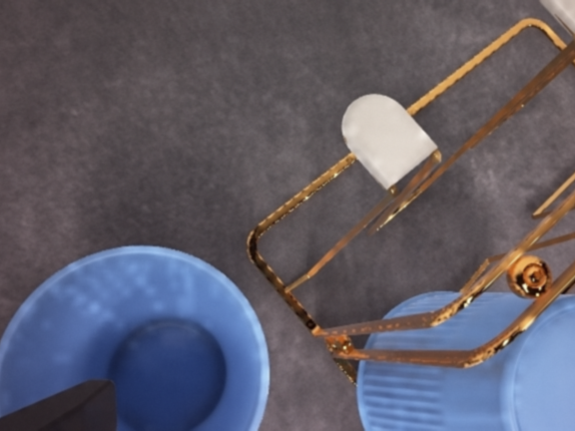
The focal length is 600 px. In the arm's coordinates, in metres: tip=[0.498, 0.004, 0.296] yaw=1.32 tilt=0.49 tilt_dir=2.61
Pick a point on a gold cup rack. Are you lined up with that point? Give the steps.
Gold cup rack: pixel (394, 152)
Where the gripper would land: (278, 387)
Offset right in the picture ≈ 0.020 m
Offset up in the picture ≈ 0.070 m
Picture right, in the arm's axes = (cos(yaw), sin(yaw)) = (cos(1.32), sin(1.32)) = (0.248, 0.969)
Picture up, in the arm's axes = (-sin(yaw), cos(yaw)) = (-0.969, 0.248)
Move = offset right × picture right + offset up × picture up = 0.020 × (0.248, 0.969) + 0.070 × (-0.969, 0.248) = (-0.063, 0.037) m
Goal = tip + move = (0.498, 0.004) + (-0.063, 0.037) = (0.435, 0.041) m
Length of the move = √((-0.063)² + 0.037²) = 0.073 m
Lined up (within 0.02 m)? 0.073 ≥ 0.02, so no
